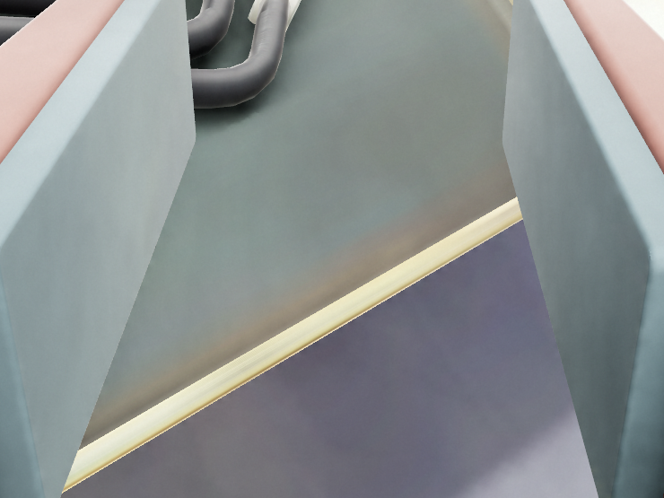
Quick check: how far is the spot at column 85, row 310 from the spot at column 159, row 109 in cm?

3 cm.

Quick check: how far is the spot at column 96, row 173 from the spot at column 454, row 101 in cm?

10 cm.

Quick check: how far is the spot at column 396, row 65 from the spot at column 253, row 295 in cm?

5 cm.

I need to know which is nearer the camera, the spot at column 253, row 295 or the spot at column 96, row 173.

The spot at column 96, row 173.

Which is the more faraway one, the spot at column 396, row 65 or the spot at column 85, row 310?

The spot at column 396, row 65.

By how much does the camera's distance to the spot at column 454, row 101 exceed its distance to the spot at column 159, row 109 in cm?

7 cm.

